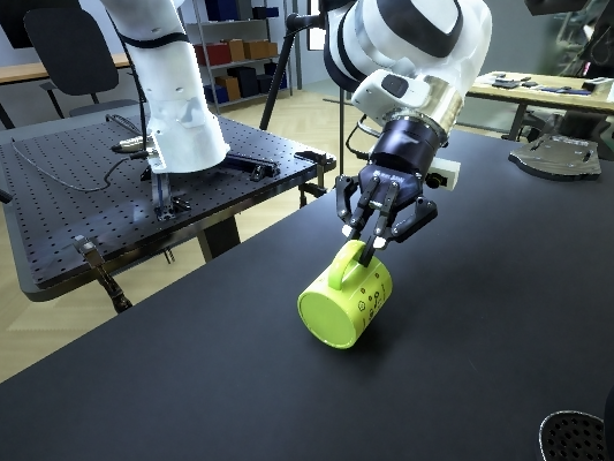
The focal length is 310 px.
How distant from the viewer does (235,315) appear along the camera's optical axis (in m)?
0.439

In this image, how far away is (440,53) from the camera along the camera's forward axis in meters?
0.341

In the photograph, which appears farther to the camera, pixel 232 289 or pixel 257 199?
pixel 257 199

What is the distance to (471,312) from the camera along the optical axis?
16.51 inches

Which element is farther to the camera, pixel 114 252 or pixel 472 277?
pixel 114 252

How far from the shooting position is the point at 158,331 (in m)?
0.425

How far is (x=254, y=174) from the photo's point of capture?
715 millimetres

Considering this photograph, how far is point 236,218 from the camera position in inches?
77.46

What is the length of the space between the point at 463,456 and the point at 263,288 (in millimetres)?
314

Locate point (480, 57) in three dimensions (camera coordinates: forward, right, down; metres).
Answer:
(0.367, 0.212, -0.211)

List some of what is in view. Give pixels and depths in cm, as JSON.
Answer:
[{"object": "yellow green mug", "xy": [323, 304], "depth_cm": 35.0}, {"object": "silver metal plate", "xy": [551, 159], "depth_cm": 74.8}]

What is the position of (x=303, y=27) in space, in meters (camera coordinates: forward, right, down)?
(0.782, -0.008, -0.518)

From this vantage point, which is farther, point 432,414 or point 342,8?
point 342,8

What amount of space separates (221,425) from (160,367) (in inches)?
4.46

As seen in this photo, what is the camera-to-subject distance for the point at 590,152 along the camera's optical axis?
785mm

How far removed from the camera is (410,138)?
0.351 meters

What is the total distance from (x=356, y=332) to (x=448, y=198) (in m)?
0.450

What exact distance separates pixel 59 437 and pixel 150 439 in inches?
3.81
